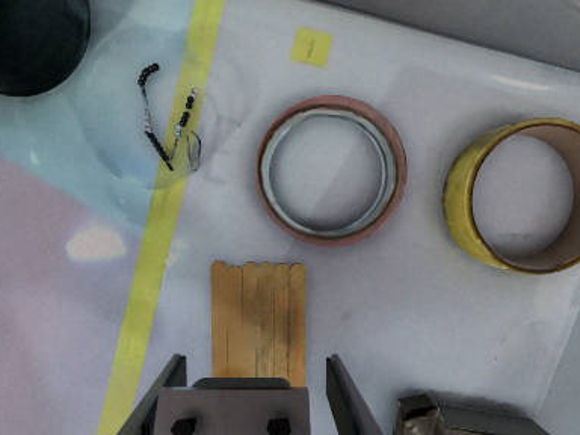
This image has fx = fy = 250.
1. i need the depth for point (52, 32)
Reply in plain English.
I'd estimate 4.6 inches.
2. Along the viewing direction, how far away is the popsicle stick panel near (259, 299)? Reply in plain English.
Maybe 6.1 inches.
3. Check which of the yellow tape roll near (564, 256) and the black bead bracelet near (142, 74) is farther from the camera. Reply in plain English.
Farther: the yellow tape roll
